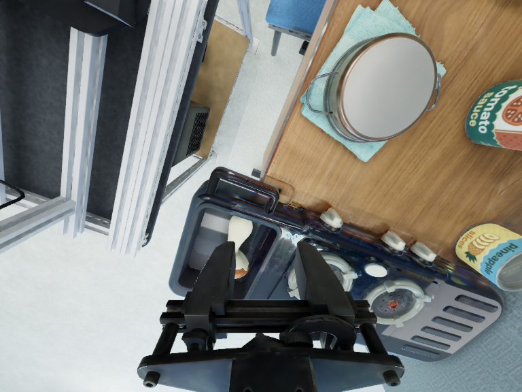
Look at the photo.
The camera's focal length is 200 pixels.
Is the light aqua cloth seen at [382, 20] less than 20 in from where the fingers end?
yes
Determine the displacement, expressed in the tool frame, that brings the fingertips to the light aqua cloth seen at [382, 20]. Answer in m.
0.109 right, then 0.166 up, then 0.124 forward
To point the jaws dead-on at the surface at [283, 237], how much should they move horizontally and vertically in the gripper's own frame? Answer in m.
0.024 right, then 0.046 down
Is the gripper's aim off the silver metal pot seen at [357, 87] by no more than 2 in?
no
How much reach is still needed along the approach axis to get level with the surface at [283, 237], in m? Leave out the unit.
0.084
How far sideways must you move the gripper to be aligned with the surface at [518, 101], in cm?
22.8 right
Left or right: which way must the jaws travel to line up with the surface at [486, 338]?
right
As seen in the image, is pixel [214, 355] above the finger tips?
no
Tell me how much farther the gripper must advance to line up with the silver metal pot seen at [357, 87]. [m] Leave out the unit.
0.092
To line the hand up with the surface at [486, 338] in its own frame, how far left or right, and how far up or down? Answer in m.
0.344 right, then 0.231 down
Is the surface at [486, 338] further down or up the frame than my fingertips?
down
